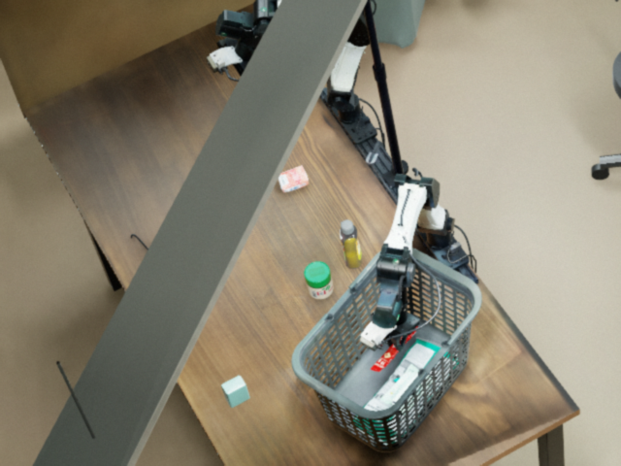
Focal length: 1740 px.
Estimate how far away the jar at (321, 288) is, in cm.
445.4
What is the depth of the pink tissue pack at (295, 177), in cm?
472.3
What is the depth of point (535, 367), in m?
4.310
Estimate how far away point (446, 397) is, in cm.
429.5
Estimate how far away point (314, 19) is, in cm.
246.1
